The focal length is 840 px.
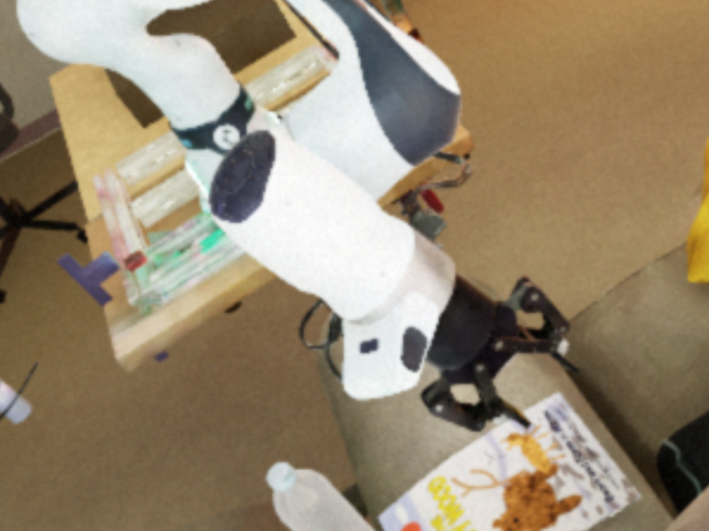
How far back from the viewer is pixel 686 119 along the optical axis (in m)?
2.311

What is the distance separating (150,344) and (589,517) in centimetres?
73.3

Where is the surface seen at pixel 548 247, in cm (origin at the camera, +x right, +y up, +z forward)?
(52.1, 4.8, 220.9)

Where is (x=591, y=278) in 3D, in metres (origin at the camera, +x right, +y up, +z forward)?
(0.596, -0.032, 2.056)

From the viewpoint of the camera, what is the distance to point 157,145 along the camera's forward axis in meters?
1.599

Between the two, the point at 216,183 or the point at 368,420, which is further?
the point at 368,420

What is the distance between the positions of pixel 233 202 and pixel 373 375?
0.157 meters

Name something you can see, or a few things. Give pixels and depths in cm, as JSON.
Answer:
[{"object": "translucent bottle", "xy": [318, 508], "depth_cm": 92.1}]

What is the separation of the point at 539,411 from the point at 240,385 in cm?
163.1

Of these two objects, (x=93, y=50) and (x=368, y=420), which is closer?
(x=368, y=420)

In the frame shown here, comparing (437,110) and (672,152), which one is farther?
(672,152)

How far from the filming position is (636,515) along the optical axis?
0.784m

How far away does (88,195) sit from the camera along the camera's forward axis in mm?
1664

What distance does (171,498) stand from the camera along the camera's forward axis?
2.217 m

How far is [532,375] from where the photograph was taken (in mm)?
958

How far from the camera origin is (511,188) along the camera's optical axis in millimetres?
2463

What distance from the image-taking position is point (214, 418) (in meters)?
2.358

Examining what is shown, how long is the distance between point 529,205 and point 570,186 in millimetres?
127
